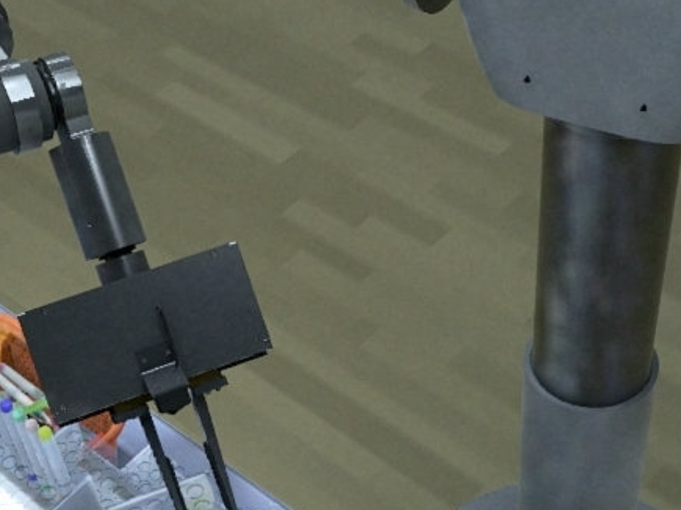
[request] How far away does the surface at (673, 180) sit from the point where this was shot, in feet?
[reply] 4.4
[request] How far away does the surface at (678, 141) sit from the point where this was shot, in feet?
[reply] 3.9
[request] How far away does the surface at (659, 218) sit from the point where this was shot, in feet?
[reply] 4.5
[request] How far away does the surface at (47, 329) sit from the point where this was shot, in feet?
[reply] 3.0
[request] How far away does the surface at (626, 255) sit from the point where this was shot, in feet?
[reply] 4.5
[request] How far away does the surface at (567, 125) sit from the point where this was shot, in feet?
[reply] 4.1
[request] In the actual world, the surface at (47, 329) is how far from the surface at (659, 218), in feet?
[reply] 2.3
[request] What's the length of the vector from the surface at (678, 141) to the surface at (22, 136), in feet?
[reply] 2.0
